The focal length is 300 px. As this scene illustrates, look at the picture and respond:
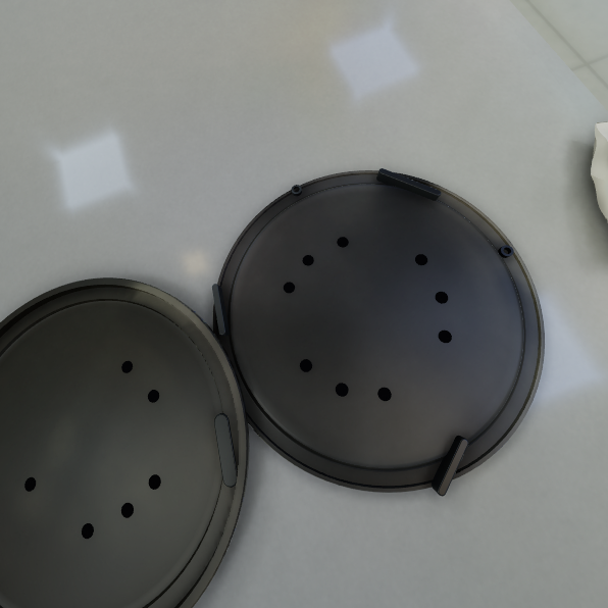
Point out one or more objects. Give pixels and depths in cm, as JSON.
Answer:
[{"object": "dark round lid", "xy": [310, 301], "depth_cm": 19.5}]

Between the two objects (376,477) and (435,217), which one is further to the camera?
(435,217)

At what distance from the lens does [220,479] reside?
17.6 cm

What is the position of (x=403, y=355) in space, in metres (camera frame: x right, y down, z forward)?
(0.059, 0.030, 0.187)

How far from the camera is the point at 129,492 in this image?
17.8 cm

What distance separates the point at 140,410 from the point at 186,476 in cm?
4.8

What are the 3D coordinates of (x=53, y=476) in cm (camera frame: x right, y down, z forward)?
(-15.4, 10.5, 18.2)

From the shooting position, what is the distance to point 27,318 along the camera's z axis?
199mm

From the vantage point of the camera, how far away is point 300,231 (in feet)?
0.672

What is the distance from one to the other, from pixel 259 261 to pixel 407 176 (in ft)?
0.396

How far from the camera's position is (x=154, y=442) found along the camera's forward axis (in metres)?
0.182

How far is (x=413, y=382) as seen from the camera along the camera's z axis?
0.184 meters

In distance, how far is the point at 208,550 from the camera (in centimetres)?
16.8

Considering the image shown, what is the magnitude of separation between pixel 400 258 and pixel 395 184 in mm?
54

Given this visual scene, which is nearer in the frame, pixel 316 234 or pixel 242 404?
pixel 242 404

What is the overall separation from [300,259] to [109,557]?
0.673 ft

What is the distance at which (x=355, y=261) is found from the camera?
7.85 inches
